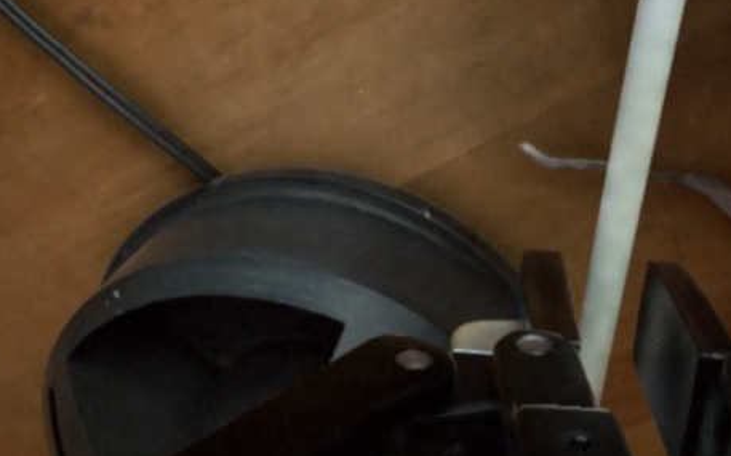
**How far away does the point at (47, 431) sit from the point where this was shot?**
11.4 inches

**Depth estimate for the point at (232, 378), please.**
11.3 inches

**How far off is the point at (45, 124) from whoever took this picture?**
12.2 inches

**Which one is closer up, the point at (402, 304) or the point at (616, 248)?**
The point at (616, 248)

